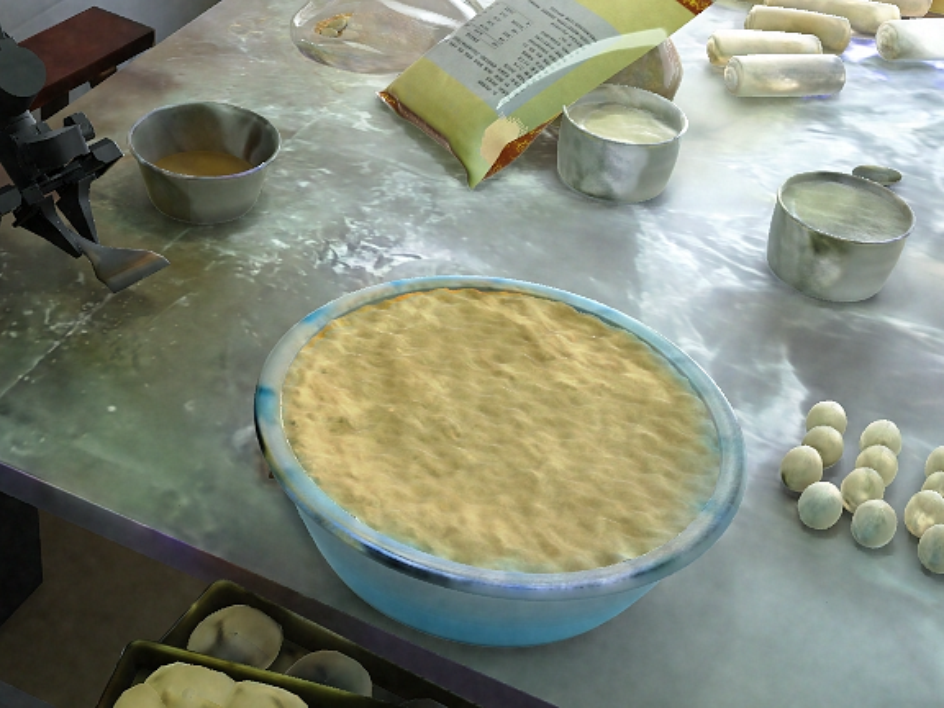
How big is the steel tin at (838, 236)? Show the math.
Real size ≈ 14.9 cm
Edge pixels: (770, 222), (903, 250)
Size in pixels = √((903 − 770)² + (250 − 222)²) = 136 px
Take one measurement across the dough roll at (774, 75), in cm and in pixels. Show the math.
Real size ≈ 17.2 cm
Edge pixels: (724, 75), (845, 75)
Size in pixels = 845 − 724 = 121 px
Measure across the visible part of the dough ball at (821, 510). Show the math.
Real size ≈ 4.6 cm
Edge pixels: (821, 481), (821, 529)
Size in pixels = 529 − 481 = 48 px
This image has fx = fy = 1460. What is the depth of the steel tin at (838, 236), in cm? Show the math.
Depth = focal length × real size ÷ size in pixels = 1460 × 14.9 ÷ 136 = 160.0 cm
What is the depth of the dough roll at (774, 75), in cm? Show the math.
Depth = focal length × real size ÷ size in pixels = 1460 × 17.2 ÷ 121 = 207.5 cm
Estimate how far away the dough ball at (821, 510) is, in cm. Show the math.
Depth = focal length × real size ÷ size in pixels = 1460 × 4.6 ÷ 48 = 139.9 cm
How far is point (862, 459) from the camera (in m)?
1.437
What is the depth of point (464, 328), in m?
1.399
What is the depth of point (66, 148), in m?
1.532
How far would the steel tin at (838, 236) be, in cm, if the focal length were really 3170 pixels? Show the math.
Depth = focal length × real size ÷ size in pixels = 3170 × 14.9 ÷ 136 = 347.3 cm
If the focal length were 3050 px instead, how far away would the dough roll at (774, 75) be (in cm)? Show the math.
Depth = focal length × real size ÷ size in pixels = 3050 × 17.2 ÷ 121 = 433.6 cm
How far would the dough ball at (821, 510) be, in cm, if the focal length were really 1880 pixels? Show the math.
Depth = focal length × real size ÷ size in pixels = 1880 × 4.6 ÷ 48 = 180.2 cm
